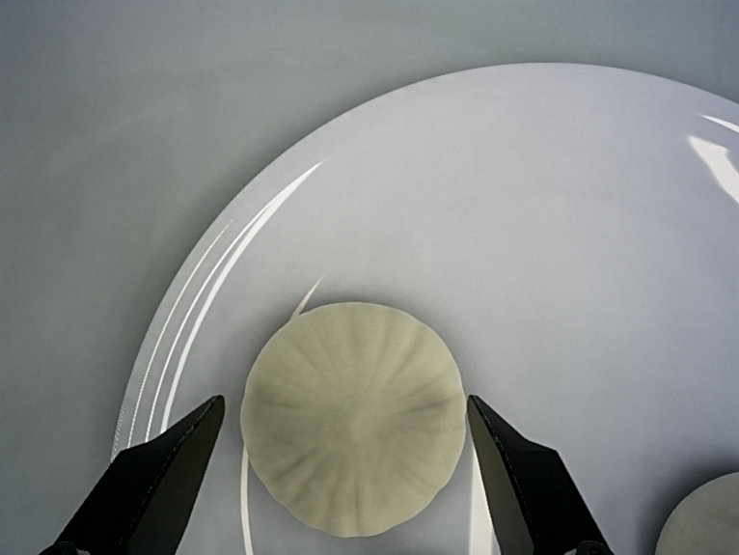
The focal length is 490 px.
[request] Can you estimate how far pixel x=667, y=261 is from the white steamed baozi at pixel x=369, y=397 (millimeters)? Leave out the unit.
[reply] 139
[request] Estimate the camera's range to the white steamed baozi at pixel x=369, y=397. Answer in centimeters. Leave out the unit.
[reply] 13.6
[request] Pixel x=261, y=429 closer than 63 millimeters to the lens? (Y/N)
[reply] N
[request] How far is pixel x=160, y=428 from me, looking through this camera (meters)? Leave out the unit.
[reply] 0.169
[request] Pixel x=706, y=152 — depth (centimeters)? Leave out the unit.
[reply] 19.3
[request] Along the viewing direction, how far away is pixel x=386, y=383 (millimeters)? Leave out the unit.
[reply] 141
